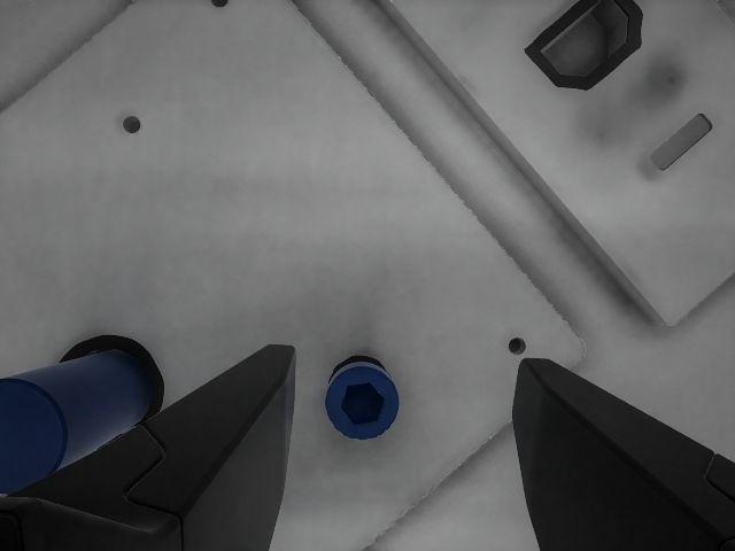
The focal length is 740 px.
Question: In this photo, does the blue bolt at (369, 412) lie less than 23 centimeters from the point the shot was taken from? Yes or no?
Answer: Yes.

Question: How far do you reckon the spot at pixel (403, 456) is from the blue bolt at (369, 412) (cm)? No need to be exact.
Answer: Approximately 2 centimeters.

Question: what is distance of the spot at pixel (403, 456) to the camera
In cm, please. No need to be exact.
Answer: Approximately 15 centimeters.

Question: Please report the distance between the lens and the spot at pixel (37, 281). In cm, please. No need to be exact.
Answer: Approximately 14 centimeters.

